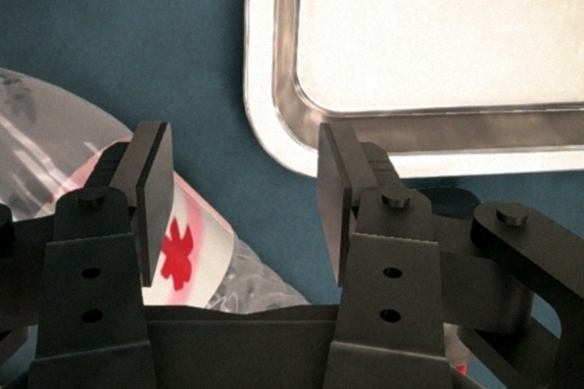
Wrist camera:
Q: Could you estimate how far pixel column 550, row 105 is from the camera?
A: ~27.2 centimeters
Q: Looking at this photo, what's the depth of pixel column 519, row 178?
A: ~28.6 centimeters
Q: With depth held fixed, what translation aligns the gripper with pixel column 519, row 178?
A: right by 11.9 centimeters, then down by 6.0 centimeters
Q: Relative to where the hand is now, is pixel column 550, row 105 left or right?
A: right
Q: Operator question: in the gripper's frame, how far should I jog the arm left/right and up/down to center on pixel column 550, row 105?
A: right by 12.6 centimeters, then down by 2.6 centimeters
